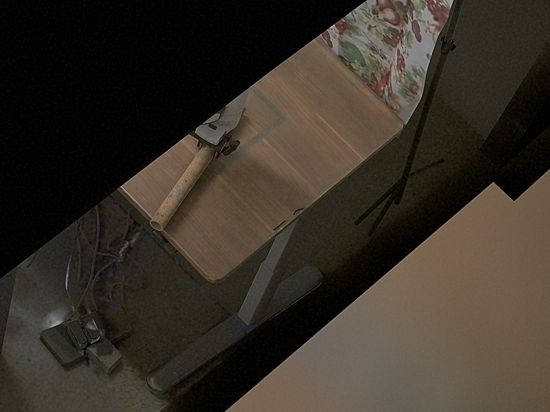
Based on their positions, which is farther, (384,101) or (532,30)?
(532,30)

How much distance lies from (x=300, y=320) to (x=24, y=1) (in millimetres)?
2745

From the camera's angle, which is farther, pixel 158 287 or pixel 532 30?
pixel 532 30

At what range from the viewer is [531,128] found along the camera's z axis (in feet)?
18.261

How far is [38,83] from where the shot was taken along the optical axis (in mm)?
2612

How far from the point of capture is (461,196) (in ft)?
18.503

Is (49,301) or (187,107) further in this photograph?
(49,301)

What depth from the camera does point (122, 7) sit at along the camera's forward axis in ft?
8.895

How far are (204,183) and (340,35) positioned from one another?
580 millimetres

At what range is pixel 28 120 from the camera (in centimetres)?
257.9

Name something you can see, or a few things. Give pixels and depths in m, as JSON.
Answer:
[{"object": "dark electrical box", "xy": [106, 331], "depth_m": 5.106}]

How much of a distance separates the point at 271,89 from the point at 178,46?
1.930m

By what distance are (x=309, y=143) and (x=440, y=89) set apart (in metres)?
1.365

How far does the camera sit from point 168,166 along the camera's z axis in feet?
14.579

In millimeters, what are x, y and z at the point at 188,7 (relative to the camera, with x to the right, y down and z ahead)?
(-136, -315, 2738)

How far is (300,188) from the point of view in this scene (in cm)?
449.7

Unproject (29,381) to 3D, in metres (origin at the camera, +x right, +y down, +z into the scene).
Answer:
(-0.712, 0.509, 5.017)

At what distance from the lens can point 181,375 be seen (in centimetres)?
509.0
